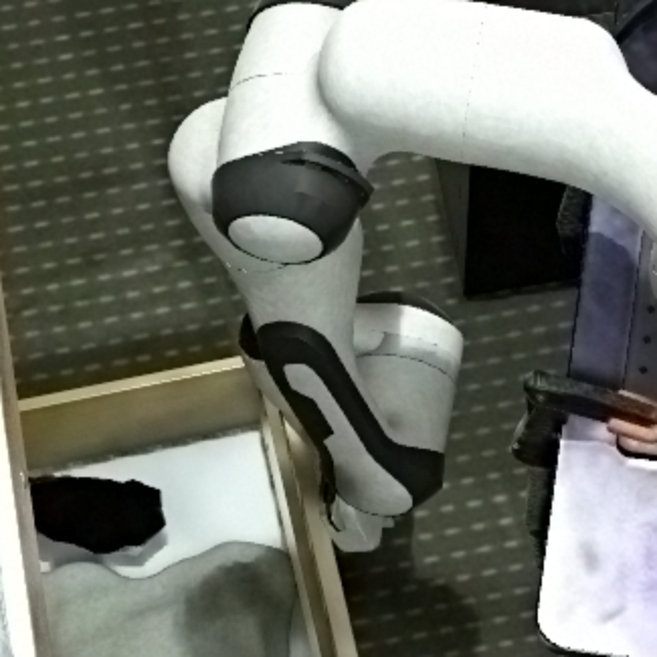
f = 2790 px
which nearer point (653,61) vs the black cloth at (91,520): point (653,61)
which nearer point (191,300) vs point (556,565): point (556,565)
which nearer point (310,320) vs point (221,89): point (310,320)
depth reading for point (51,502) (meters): 2.70
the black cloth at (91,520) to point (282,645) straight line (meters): 0.22
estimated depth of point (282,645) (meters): 2.68
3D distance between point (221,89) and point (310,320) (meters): 0.95
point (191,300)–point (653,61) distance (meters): 0.86
